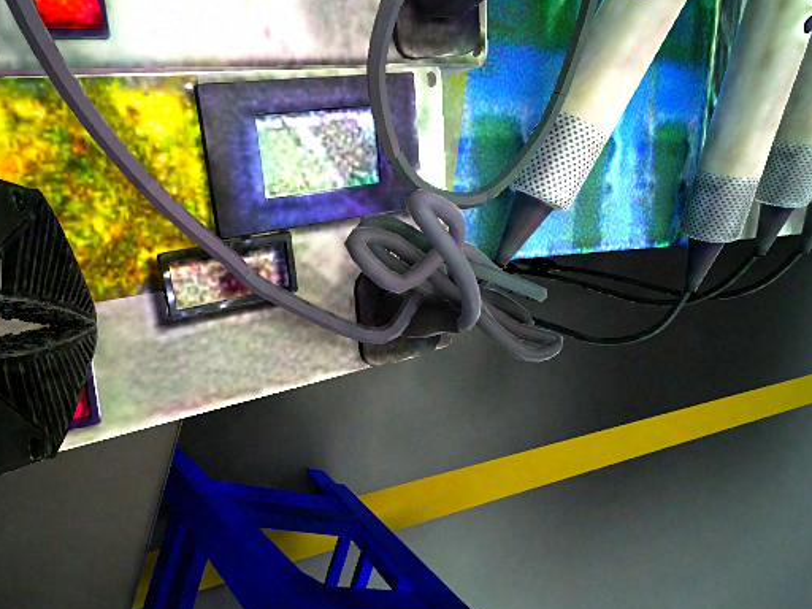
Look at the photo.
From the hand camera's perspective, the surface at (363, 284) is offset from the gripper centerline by 16 mm up.
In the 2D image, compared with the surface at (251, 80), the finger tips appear lower.
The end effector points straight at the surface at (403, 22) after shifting 95 mm to the right and 114 mm up.
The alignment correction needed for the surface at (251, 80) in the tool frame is 42 mm to the right and 85 mm up.
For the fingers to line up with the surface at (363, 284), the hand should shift 80 mm to the right.
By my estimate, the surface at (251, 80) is 239 mm from the camera.
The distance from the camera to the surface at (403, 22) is 260 mm.
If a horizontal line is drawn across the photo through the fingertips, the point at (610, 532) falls below it.
